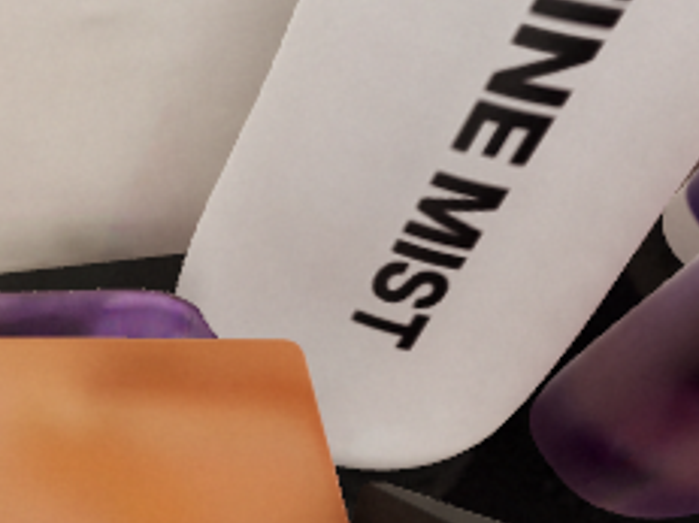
nearer item, the spot at (x=406, y=80) vs the spot at (x=37, y=267):
The spot at (x=406, y=80).
nearer item, the spot at (x=461, y=442) vs the spot at (x=46, y=382):
The spot at (x=46, y=382).
nearer item, the spot at (x=83, y=234) vs the spot at (x=155, y=451):
The spot at (x=155, y=451).
